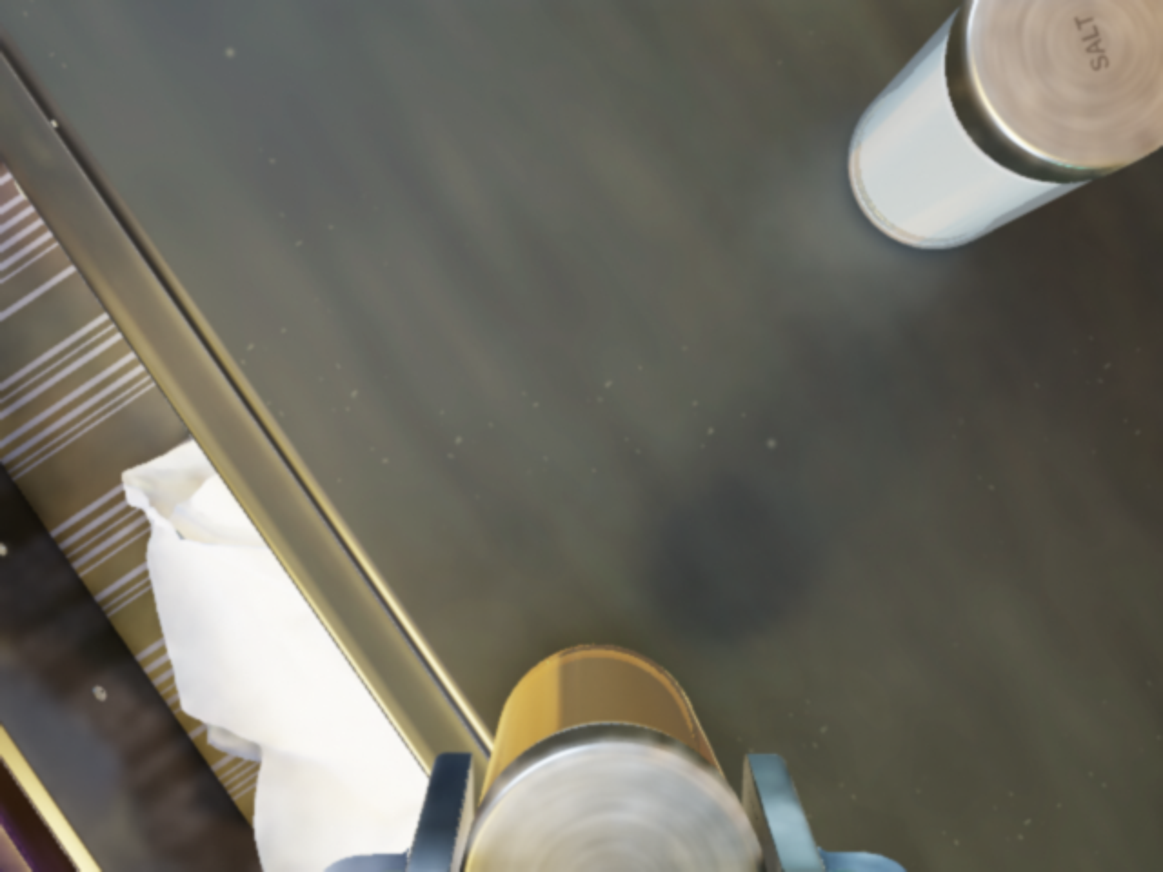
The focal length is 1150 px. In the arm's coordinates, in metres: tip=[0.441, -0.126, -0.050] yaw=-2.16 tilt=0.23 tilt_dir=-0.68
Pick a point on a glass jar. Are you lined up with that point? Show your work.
Glass jar: at (894, 188)
Going straight down, the gripper lands at: (597, 734)
Offset right in the picture ≈ 0.069 m
Offset up in the picture ≈ 0.120 m
Picture right, in the arm's axes = (cos(yaw), sin(yaw)) = (cos(-2.16), sin(-2.16)) = (-0.556, -0.831)
Picture up, in the arm's axes = (-sin(yaw), cos(yaw)) = (0.831, -0.556)
Move = offset right × picture right + offset up × picture up = 0.069 × (-0.556, -0.831) + 0.120 × (0.831, -0.556) = (0.061, -0.124) m
Target = tip + move = (0.441, -0.126) + (0.061, -0.124) = (0.502, -0.250) m
Distance to move = √(0.061² + (-0.124)²) = 0.138 m
Lined up (within 0.02 m)? 0.138 ≥ 0.02, so no
